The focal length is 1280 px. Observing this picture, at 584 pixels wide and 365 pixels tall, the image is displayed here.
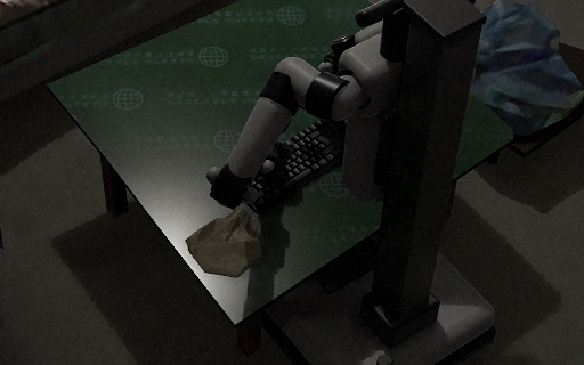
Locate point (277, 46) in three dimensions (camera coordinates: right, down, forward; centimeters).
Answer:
(-3.9, -37.5, 351.0)

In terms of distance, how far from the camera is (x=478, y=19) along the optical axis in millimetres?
2421

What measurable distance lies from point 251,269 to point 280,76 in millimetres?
559

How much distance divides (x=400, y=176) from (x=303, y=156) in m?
0.50

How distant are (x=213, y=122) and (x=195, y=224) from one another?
1.113 feet

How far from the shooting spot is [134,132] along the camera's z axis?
3.29 meters

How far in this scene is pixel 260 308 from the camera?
2950mm

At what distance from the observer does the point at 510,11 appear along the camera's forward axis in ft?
12.32

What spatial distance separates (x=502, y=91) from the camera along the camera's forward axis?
11.860 ft

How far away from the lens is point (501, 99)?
11.794 feet

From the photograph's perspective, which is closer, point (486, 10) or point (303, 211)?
point (303, 211)

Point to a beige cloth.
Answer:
(236,244)

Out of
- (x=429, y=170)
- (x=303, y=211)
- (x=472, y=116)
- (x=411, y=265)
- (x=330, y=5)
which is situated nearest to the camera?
(x=429, y=170)

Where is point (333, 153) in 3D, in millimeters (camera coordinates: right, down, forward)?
(105, -74, 3234)

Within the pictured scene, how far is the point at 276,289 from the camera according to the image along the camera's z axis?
298.0 centimetres

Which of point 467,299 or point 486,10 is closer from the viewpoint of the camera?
point 467,299

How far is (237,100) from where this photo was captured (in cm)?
337.1

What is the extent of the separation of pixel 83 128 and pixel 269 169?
593 millimetres
